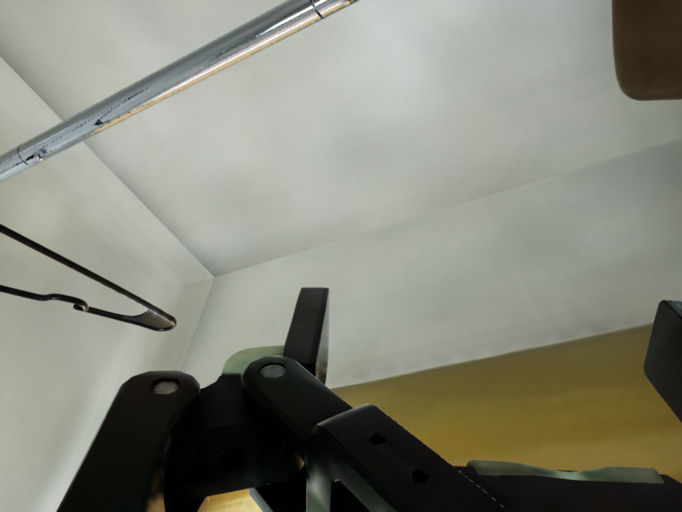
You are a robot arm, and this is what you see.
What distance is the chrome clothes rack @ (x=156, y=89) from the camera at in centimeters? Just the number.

53.2

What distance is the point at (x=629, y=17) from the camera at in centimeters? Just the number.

138.2

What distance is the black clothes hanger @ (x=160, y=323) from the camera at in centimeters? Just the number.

72.8

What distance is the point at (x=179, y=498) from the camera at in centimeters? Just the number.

11.0

